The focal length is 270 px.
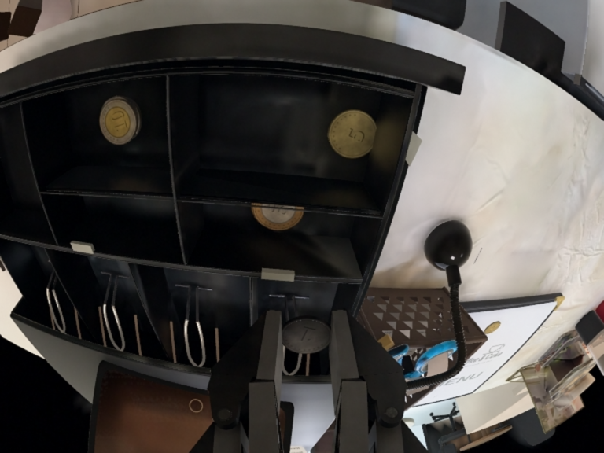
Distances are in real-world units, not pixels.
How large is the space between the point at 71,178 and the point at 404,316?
271 millimetres

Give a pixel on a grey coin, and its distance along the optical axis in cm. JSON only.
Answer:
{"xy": [294, 336], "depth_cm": 11.6}

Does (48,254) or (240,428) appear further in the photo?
(48,254)

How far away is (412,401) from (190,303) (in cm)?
28.7

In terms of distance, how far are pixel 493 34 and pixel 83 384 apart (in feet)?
3.82

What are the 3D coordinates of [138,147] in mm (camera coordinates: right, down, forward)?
(-96, -46, 136)

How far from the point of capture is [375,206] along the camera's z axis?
12.9cm

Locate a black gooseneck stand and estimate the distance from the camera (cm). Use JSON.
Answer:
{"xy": [456, 248], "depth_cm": 19.5}

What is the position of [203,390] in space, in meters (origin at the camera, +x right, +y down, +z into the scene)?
(-0.076, 0.126, 0.175)

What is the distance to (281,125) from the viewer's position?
0.442 feet

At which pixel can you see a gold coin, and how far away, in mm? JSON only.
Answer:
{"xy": [354, 134], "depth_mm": 136}

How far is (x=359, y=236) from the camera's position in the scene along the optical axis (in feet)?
0.51

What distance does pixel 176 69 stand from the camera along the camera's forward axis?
8.5 centimetres

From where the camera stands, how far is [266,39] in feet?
0.26

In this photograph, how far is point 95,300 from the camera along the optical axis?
0.19 meters

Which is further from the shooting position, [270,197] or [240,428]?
[270,197]

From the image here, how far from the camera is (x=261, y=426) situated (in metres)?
0.06

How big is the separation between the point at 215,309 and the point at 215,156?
5.11 inches

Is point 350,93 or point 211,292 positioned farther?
point 211,292

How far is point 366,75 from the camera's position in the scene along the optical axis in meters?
0.12
